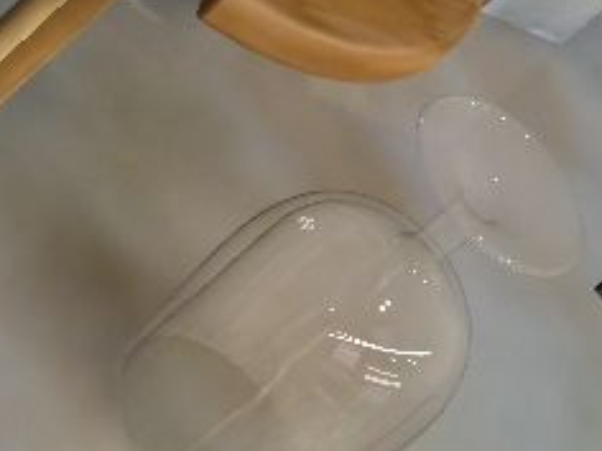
distance from the clear wine glass at pixel (286, 429) to the spot at pixel (595, 47) is roughly 0.38m
The spot at pixel (223, 164) lies at a distance from the spot at pixel (26, 57) of about 0.31m.
The clear wine glass at pixel (286, 429) lies at roughly 1.86m from the camera.
In this photo, of the spot at pixel (26, 57) and the spot at pixel (128, 72), the more distant one is the spot at pixel (128, 72).
